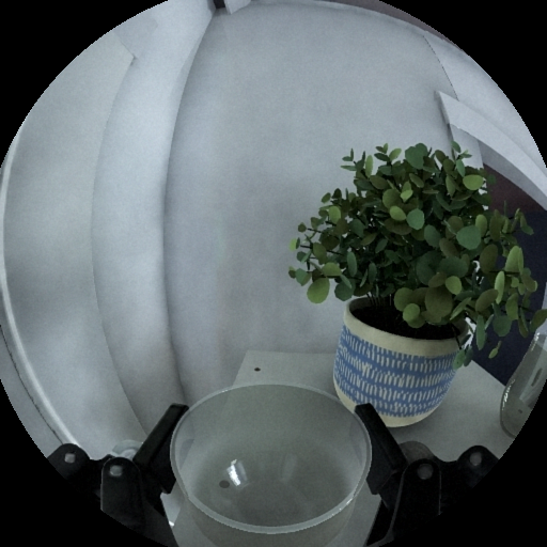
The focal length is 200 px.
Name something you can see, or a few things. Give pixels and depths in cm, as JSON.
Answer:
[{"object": "potted plant", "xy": [424, 356], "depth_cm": 11.4}, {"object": "stemless glass", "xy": [305, 472], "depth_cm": 9.0}]

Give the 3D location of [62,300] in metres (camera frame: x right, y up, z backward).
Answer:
(-0.195, -0.025, -0.112)

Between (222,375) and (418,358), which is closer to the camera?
(418,358)

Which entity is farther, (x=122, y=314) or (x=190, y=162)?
(x=190, y=162)

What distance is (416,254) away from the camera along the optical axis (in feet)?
0.437

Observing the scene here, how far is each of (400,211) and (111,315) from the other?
326 mm

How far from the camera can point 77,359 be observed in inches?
4.72

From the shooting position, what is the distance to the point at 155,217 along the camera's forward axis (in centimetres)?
29.9

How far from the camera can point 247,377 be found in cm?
24.4

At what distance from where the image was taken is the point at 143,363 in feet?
0.863

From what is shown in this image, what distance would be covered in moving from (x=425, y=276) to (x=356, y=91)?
41.3 cm

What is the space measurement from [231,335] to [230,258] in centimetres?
14.1

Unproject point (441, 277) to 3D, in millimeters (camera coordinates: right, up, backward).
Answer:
(75, -2, -68)

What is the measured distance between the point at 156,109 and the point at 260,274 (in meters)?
0.355

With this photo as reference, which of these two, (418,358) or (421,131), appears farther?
(421,131)

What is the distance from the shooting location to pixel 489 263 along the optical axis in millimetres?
69

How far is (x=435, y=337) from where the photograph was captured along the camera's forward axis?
134mm

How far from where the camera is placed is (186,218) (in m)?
0.323
